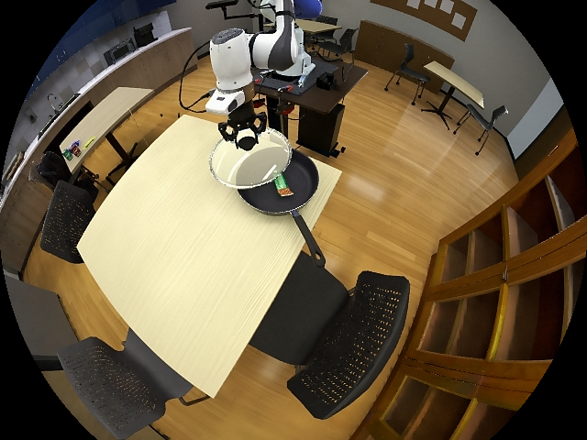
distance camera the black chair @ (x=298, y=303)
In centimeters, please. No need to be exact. About 81 cm
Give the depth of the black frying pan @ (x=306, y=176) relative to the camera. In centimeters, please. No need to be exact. About 73 cm
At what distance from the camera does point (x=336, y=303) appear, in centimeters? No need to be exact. About 81 cm
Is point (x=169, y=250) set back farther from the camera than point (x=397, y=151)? No
